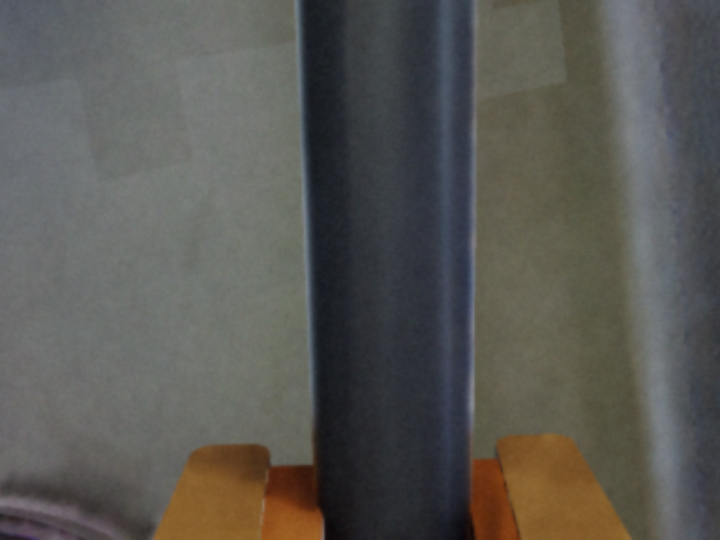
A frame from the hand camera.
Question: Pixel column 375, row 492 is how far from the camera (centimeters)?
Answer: It's roughly 5.5 cm from the lens.

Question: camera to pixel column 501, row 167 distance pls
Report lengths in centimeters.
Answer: Looks like 21.7 cm.

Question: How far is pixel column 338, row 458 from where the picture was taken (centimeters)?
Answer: Approximately 5.5 cm.

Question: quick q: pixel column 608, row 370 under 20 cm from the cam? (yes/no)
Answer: no

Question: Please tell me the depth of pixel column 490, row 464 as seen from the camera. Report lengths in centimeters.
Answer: Around 6.1 cm.

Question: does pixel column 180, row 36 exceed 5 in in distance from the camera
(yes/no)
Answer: yes

